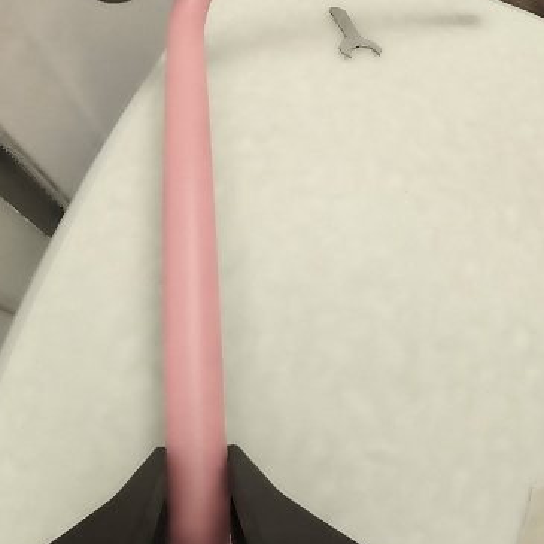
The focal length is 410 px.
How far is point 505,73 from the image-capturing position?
0.658 feet

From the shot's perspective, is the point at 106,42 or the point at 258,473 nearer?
the point at 258,473

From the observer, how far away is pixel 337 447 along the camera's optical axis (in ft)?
0.446

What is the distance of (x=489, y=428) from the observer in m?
0.134

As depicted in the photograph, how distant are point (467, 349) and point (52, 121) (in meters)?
0.287

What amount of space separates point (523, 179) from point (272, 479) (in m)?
0.178

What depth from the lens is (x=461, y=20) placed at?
22.1cm

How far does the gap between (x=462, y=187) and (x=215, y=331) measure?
0.135 m

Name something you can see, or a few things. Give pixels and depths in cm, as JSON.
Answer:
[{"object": "small gray wrench", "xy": [353, 42], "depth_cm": 20.8}]

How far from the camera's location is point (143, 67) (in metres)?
0.351

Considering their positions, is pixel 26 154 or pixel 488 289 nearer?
pixel 488 289

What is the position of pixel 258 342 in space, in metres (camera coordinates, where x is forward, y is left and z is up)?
(0.152, 0.005, -0.026)

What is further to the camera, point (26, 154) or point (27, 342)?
point (26, 154)

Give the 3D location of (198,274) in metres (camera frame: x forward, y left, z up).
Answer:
(0.111, 0.020, -0.001)

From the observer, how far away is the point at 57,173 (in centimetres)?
26.6

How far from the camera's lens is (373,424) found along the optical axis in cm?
13.8

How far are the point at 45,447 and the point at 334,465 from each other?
0.385 ft

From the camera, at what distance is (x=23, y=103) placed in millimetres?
213
